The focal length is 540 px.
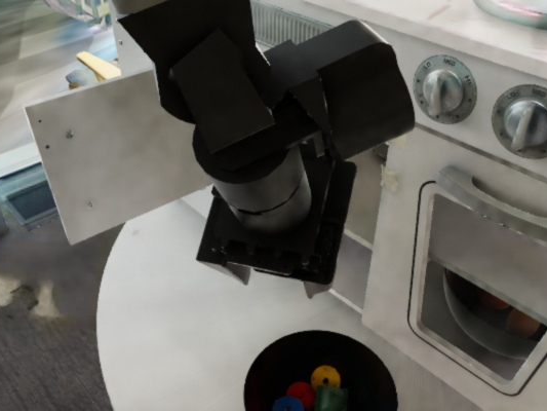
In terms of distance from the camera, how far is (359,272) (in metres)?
0.737

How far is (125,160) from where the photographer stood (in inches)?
24.52

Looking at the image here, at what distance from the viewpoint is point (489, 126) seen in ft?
1.426

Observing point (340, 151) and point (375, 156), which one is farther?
point (375, 156)

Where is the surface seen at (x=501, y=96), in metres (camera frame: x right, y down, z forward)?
(0.176, -0.084, 0.415)

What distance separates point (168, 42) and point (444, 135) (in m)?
0.311

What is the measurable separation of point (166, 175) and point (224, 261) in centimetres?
28.3

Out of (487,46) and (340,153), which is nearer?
(340,153)

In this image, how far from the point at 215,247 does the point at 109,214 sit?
296 mm

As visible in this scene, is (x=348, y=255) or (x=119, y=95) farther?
(x=348, y=255)

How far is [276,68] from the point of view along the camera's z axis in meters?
0.291

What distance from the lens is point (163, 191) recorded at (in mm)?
681

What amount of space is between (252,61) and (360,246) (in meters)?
0.560

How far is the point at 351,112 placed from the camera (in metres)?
0.293

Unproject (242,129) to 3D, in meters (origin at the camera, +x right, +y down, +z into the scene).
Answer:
(-0.015, -0.037, 0.263)

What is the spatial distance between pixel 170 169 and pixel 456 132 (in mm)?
353

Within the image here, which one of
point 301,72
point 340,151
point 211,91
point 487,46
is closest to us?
point 211,91

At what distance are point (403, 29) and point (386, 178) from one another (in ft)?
0.493

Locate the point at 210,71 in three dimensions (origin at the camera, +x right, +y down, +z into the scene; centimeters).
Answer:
(-2.8, -6.0, 24.2)

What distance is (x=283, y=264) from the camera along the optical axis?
382mm

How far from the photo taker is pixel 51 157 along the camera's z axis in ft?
1.855

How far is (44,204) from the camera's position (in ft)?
7.060

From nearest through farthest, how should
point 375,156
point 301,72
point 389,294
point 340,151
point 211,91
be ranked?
point 211,91 < point 301,72 < point 340,151 < point 389,294 < point 375,156
